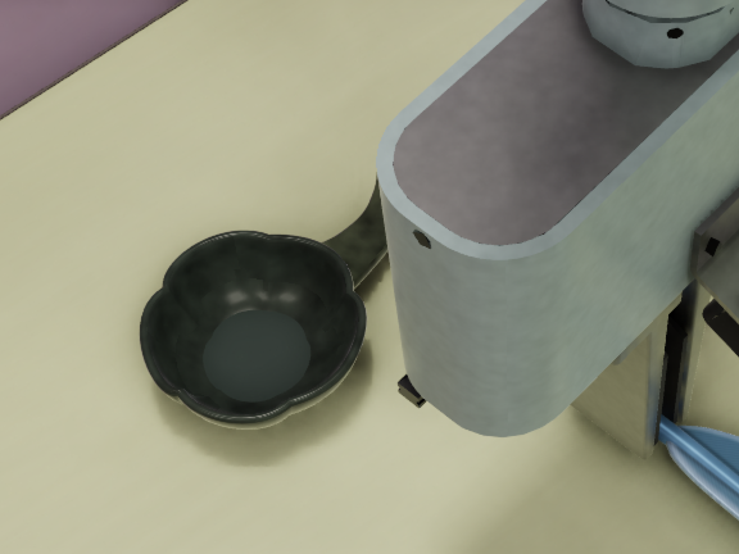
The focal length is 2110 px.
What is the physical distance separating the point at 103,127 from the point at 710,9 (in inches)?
12.01

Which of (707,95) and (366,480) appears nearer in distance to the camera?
(707,95)

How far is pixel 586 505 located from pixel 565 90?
0.628 ft

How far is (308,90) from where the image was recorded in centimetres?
70.4

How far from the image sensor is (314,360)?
63.9 centimetres

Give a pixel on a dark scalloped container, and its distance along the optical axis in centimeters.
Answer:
[250, 321], 64.9 centimeters

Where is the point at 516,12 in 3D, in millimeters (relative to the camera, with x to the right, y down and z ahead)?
(33, -59, 471)

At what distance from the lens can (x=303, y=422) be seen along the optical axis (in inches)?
25.02

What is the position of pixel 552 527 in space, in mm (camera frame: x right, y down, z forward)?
(53, 73, 612)

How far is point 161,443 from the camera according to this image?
2.082 feet

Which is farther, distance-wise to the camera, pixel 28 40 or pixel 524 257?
pixel 28 40

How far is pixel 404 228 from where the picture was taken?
0.447 metres

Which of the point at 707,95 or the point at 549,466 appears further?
the point at 549,466

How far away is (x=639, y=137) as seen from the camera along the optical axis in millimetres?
450

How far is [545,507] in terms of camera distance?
61.6cm

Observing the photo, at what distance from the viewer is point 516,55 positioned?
464 mm

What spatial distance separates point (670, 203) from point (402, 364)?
183mm

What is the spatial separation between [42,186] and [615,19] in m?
0.285
